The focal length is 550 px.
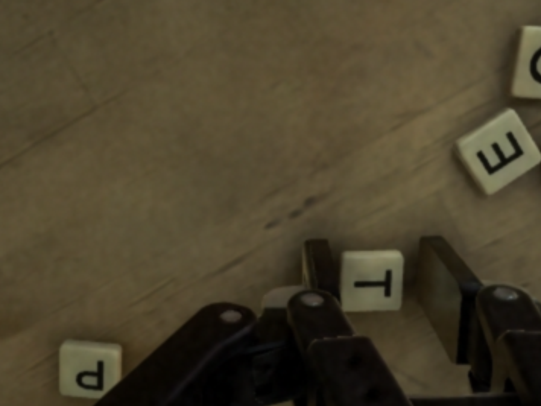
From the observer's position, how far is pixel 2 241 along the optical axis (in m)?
0.168

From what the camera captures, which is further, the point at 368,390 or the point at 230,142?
the point at 230,142

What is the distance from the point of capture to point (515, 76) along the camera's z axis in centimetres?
15.0

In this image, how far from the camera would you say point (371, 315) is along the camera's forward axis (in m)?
0.177

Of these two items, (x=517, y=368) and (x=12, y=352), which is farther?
(x=12, y=352)

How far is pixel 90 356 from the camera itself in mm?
175

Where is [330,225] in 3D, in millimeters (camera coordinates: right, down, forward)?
(18, 7, 168)

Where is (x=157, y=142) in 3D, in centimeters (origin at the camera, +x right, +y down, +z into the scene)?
(-3.3, -1.8, 16.0)

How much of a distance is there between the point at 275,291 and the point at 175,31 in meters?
0.076

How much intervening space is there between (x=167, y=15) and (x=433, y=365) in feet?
0.452

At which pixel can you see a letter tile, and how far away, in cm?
(379,280), 16.8 cm

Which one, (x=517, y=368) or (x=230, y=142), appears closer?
(x=517, y=368)

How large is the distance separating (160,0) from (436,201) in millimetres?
98

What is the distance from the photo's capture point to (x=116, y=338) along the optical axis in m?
0.179

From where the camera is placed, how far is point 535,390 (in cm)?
8.6

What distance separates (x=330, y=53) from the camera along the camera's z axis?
0.152 m

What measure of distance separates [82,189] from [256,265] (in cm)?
5.7

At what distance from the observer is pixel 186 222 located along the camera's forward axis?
0.167 metres
